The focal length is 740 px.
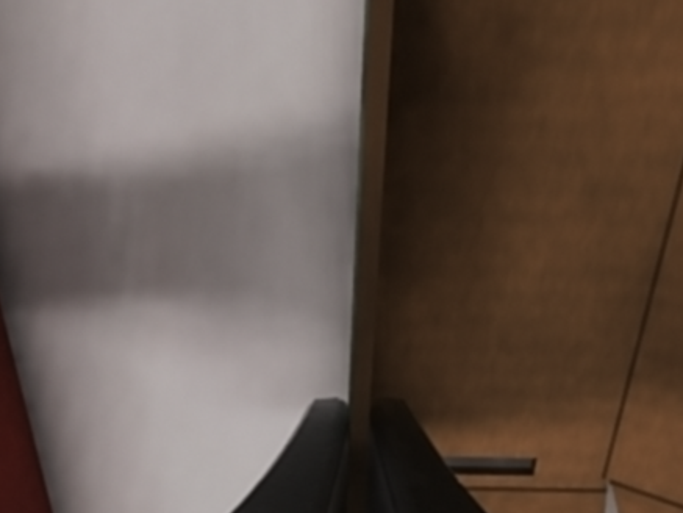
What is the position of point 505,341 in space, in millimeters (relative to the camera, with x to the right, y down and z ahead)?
(30, 16, 132)

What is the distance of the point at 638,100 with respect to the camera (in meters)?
0.114

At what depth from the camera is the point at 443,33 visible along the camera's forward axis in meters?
0.109

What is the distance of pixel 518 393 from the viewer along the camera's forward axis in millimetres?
136

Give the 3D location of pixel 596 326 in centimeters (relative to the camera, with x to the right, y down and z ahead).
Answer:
(4.5, 1.3, 13.0)

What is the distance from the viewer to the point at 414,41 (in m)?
0.110

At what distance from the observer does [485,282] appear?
12.6 centimetres

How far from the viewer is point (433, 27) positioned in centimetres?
10.9

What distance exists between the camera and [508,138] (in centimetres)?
11.6

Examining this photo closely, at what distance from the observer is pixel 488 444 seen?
0.464ft

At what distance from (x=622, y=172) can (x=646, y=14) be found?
0.93 inches

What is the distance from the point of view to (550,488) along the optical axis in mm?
146

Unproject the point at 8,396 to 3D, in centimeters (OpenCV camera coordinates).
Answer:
(-6.3, 2.7, 13.8)
